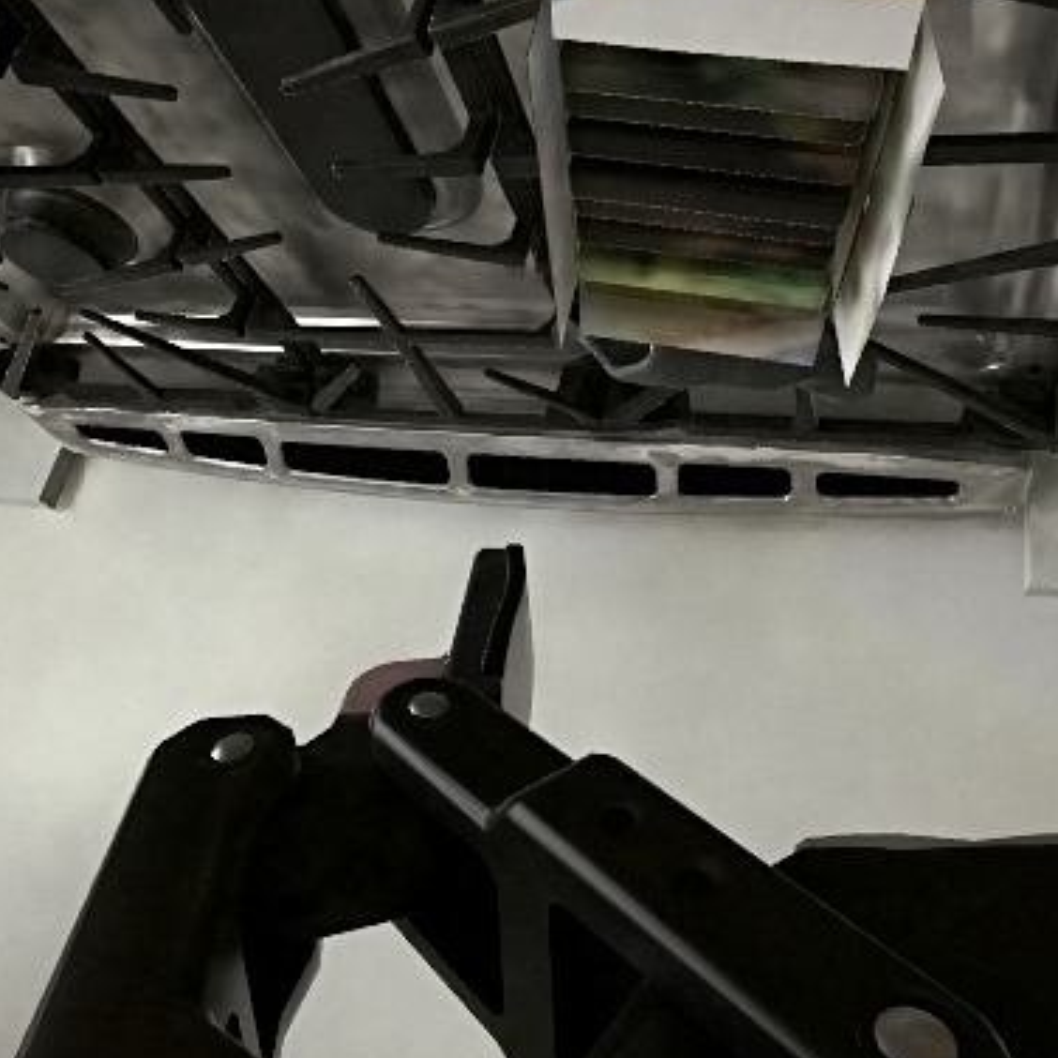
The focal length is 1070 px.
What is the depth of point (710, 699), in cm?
69.8
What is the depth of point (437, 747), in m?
0.103
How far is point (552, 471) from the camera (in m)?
0.736
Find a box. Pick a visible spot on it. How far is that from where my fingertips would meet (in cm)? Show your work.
Where the fingertips would meet: pixel (808, 561), depth: about 16.7 cm
Box: pixel (595, 178), depth: about 30.7 cm
Ahead = object depth - fingertip depth = 30.7 - 16.7 = 14.0 cm
Right of the fingertips: about -3.0 cm
Down from the fingertips: about -9.0 cm
Straight-line distance = sqrt(ahead^2 + right^2 + down^2) = sqrt(14.0^2 + (-3.0)^2 + (-9.0)^2) = 16.9 cm
